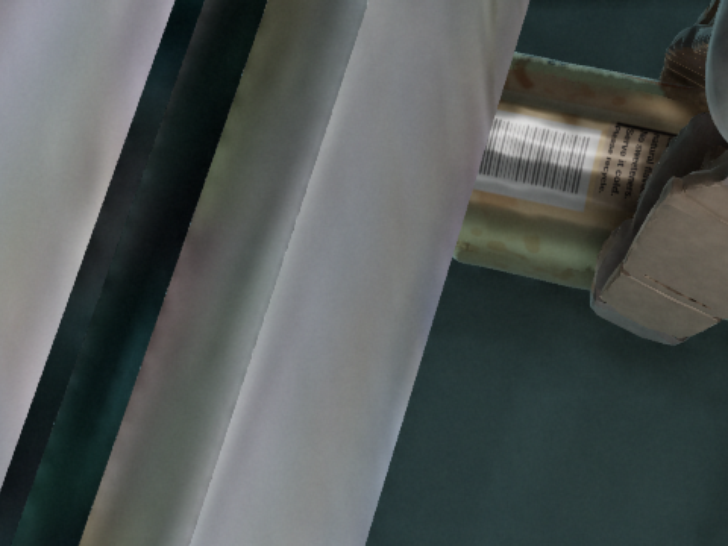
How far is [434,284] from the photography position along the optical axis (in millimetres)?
612

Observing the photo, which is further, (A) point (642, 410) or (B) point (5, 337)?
(A) point (642, 410)

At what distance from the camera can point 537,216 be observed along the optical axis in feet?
2.594

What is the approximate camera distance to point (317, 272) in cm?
50.2

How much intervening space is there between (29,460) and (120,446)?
0.129 m

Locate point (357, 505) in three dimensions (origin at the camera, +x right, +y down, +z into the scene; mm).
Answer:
(-1, 50, 579)

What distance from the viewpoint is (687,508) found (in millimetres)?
821

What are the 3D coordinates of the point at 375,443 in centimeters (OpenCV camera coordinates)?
(0.2, 3.7, 58.4)

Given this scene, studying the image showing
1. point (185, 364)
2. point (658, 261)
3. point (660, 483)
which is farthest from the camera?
point (660, 483)

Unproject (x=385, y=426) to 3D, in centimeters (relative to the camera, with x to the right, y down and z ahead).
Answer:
(0.5, 3.4, 59.2)

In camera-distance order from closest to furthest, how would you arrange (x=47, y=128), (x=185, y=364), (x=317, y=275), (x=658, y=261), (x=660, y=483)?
(x=47, y=128) → (x=185, y=364) → (x=317, y=275) → (x=658, y=261) → (x=660, y=483)

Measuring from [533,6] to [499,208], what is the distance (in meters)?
0.133

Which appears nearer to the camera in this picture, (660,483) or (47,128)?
(47,128)

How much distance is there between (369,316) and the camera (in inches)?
21.76

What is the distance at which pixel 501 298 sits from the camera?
859mm

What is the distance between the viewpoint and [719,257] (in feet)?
2.405

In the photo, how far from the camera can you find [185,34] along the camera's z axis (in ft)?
2.072

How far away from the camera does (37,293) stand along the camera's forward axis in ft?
1.163

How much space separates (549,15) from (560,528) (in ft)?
0.596

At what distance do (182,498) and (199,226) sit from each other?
52 millimetres

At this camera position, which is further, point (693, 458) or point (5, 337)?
point (693, 458)

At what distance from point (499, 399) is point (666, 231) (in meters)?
0.129

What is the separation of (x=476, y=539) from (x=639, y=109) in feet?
0.461
